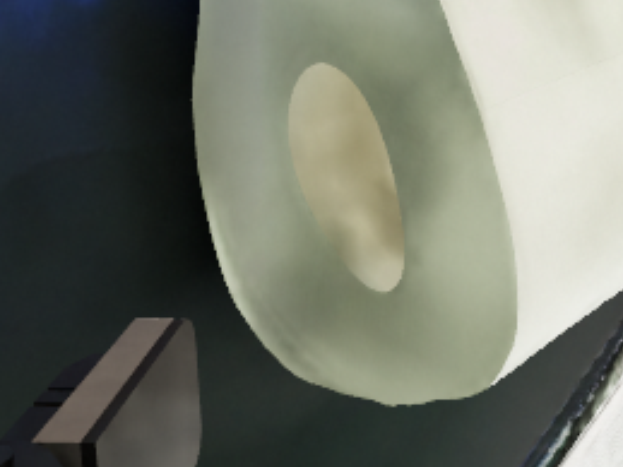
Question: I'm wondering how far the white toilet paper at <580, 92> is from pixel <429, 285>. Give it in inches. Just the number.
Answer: 1.8

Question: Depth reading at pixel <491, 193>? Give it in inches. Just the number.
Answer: 7.3

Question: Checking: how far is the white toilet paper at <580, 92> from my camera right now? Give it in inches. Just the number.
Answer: 7.7

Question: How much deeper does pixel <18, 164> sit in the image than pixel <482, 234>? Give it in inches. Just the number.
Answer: 1.3

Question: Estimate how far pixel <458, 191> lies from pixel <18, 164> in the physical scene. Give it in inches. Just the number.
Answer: 3.5

